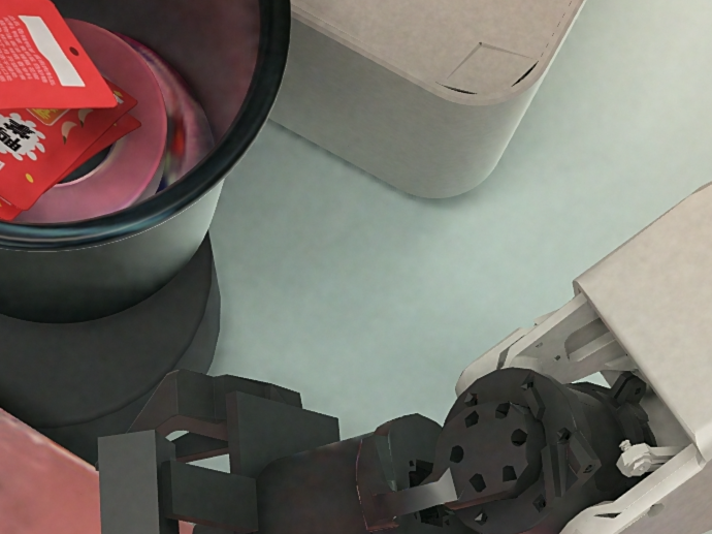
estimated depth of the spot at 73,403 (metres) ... 1.3
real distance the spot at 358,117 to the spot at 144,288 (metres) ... 0.2
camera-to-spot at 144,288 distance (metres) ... 1.3
